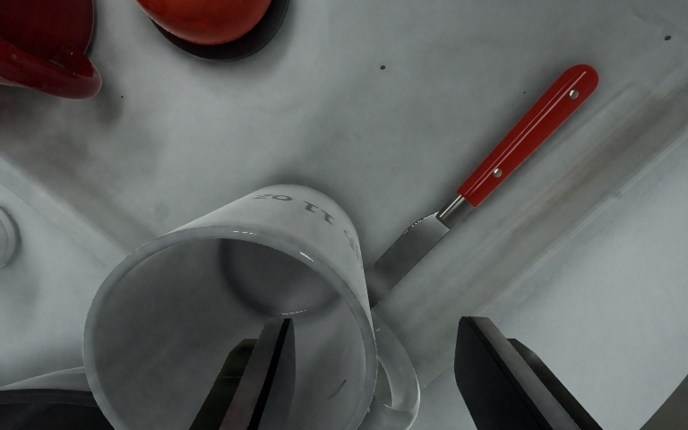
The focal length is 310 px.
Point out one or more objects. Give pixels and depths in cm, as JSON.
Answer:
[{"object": "red handled knife", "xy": [407, 247], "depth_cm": 17.5}]

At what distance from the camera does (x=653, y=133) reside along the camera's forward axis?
6.06 inches

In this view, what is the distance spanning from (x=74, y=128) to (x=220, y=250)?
100 millimetres

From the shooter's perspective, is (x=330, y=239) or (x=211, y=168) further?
(x=211, y=168)

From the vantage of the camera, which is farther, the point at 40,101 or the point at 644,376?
the point at 644,376

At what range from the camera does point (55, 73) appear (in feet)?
0.378

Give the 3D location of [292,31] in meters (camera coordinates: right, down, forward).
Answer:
(-0.026, -0.091, 0.156)

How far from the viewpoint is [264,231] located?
0.079 metres

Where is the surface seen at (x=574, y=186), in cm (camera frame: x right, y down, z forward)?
(12.3, -1.5, 16.7)

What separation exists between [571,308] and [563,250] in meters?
0.066

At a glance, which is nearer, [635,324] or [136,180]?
[136,180]

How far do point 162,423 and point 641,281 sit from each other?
258mm

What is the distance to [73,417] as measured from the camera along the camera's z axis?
8.02 inches

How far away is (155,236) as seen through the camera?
0.566 feet

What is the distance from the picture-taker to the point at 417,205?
175 mm

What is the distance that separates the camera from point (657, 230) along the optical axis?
18.4cm

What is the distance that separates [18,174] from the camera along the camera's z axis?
0.147 m

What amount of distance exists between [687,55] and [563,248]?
0.387 ft
